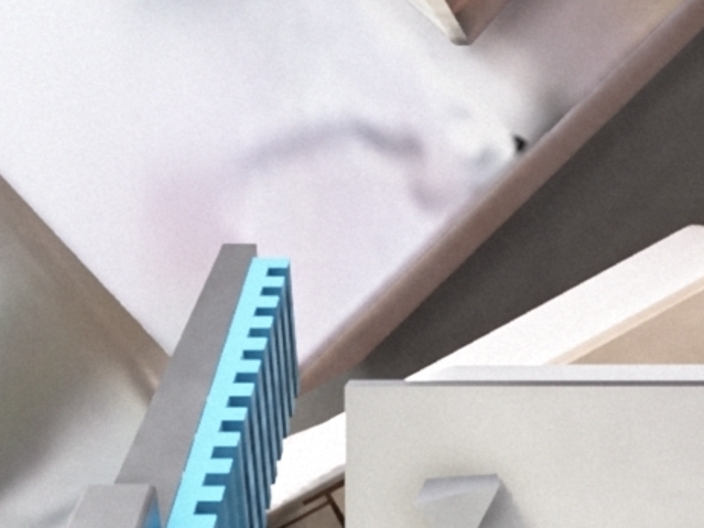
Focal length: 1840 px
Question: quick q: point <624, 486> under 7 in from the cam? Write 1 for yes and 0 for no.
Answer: 1

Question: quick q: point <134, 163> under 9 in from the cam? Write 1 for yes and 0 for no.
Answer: 0

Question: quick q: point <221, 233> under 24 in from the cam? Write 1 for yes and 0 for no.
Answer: 1

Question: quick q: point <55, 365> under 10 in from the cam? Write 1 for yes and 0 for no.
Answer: 0

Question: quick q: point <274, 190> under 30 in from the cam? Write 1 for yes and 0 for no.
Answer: 1

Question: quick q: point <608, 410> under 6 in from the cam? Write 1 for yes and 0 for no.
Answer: 1

